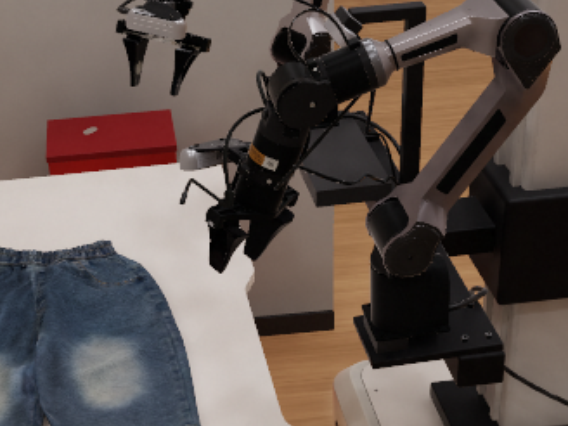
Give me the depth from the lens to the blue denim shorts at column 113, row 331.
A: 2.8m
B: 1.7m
B: 1.7m
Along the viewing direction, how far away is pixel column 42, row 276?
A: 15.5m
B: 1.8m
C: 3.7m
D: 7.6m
B: 1.8m
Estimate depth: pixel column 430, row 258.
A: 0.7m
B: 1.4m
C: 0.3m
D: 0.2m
B: 1.4m
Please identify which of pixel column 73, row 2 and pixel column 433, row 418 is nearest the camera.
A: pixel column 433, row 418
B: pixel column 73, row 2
A: pixel column 433, row 418
